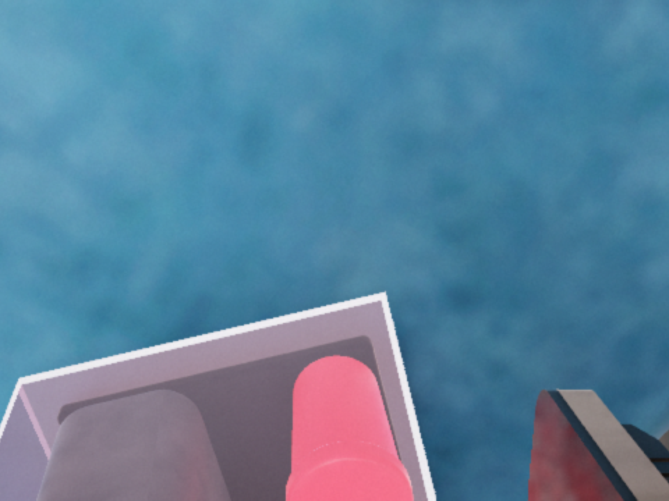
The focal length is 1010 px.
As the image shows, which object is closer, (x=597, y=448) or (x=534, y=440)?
(x=597, y=448)

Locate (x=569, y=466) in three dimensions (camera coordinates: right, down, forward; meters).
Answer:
(0.030, 0.028, 0.131)

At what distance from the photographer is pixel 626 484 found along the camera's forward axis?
11.6 cm

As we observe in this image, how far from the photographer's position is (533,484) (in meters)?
0.148

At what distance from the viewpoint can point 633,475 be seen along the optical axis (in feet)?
0.388

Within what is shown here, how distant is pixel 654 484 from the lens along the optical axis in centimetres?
11.6

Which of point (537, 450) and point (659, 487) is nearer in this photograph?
point (659, 487)

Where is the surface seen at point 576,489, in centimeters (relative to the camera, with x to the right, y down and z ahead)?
(3.0, 3.0, 12.9)

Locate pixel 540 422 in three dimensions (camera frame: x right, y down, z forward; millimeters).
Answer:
(29, 24, 145)

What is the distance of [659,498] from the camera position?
113 millimetres

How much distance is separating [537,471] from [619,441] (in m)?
0.022

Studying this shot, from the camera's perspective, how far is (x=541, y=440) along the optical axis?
5.67 inches

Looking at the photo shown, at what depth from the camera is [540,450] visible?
0.145m

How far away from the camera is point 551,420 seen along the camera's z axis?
0.140 m

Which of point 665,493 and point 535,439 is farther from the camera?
point 535,439

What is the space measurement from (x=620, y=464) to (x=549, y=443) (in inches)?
0.77

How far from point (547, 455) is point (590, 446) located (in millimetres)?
17

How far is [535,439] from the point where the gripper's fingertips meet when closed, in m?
0.043

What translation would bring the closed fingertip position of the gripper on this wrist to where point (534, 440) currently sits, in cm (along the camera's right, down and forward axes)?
(4.3, 0.1, -0.3)

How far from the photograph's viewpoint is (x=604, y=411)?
136 millimetres
